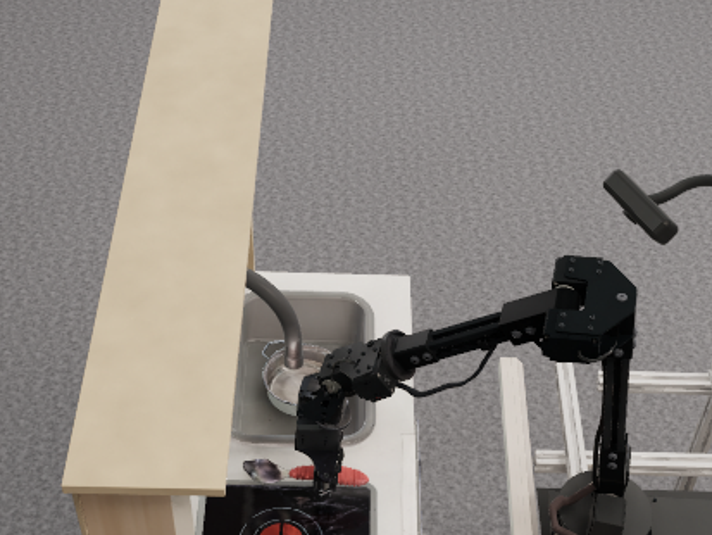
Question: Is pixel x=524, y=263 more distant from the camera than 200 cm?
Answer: Yes

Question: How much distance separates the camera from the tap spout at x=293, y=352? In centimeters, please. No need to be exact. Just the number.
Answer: 138

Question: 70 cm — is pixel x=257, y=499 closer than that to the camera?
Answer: No

